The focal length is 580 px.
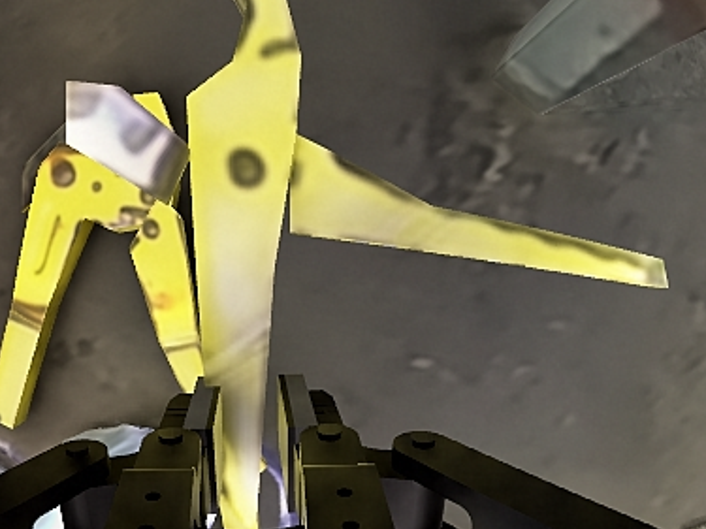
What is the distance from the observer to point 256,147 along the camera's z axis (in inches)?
5.64

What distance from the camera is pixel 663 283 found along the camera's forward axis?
0.526 feet

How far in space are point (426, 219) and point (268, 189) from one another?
4.2 cm

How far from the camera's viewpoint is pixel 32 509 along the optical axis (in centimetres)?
8.1

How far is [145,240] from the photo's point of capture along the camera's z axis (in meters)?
0.298

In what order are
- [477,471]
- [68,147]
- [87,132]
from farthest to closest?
[68,147] > [87,132] > [477,471]

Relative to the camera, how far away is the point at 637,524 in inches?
3.14

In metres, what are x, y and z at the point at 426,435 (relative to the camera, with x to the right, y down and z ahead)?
(0.015, 0.033, 0.111)

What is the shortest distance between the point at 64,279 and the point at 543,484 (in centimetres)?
28.8

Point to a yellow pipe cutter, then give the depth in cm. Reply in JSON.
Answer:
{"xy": [230, 187], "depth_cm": 14.2}

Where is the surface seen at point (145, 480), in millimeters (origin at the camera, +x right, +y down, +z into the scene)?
(-32, 34, 83)

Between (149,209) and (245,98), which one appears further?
(149,209)

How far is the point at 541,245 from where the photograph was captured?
15.6 cm

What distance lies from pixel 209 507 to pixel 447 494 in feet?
0.181

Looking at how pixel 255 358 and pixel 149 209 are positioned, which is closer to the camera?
pixel 255 358

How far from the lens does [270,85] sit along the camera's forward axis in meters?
0.144

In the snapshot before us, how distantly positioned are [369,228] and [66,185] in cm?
21.8

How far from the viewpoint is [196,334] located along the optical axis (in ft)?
0.986
